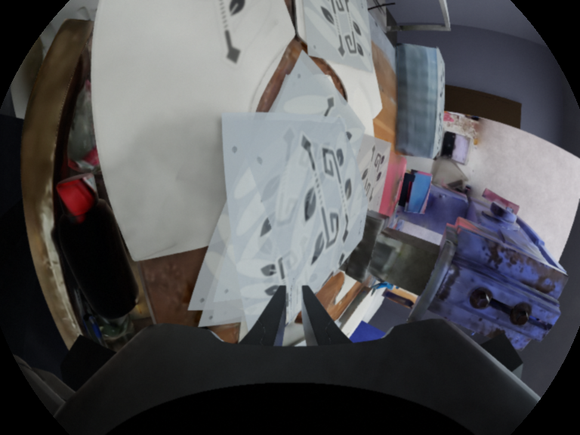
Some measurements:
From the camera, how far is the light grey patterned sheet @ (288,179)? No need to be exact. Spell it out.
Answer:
twelve centimetres
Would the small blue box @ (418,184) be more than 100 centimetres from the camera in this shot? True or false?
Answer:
false
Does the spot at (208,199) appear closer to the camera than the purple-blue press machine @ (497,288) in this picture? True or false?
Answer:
true
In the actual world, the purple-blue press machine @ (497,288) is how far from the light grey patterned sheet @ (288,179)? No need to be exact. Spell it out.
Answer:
twenty-seven centimetres
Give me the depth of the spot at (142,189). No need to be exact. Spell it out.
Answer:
nine centimetres
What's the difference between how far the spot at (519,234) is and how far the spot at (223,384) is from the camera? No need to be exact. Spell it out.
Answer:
twenty-one centimetres
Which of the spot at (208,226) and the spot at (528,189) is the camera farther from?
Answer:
the spot at (528,189)
